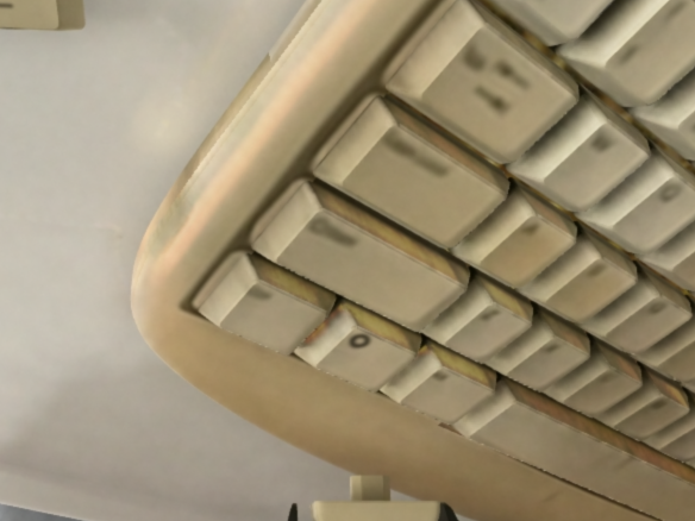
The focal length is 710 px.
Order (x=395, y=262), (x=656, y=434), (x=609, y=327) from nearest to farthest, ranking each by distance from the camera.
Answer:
1. (x=395, y=262)
2. (x=609, y=327)
3. (x=656, y=434)

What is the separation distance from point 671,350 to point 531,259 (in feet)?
0.157

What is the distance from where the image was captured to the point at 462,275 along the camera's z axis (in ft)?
0.463

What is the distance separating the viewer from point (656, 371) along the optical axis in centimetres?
17.9

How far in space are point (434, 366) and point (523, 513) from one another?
0.089 metres

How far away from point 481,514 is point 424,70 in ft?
0.508

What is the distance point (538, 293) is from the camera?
0.146m

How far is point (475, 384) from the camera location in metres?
0.159

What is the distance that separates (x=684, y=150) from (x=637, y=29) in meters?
0.030

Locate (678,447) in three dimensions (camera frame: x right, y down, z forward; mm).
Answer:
(83, 47, 187)

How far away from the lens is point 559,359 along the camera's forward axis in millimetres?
158

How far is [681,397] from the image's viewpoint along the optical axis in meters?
0.178

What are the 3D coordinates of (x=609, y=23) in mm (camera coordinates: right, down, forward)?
(38, -35, 111)

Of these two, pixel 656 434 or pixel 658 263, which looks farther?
pixel 656 434

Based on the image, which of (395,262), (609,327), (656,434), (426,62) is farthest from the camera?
(656,434)

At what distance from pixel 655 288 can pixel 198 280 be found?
9.1cm

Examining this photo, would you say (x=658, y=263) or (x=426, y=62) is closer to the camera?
(x=426, y=62)

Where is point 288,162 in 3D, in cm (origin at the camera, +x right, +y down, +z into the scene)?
(-1.0, -1.7, 12.1)

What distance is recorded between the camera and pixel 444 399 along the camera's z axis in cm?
16.1

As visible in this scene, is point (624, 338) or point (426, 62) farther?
point (624, 338)

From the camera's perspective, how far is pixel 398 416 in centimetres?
17.2

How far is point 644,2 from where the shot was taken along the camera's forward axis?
10.8 cm

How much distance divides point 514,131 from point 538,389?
2.72 inches
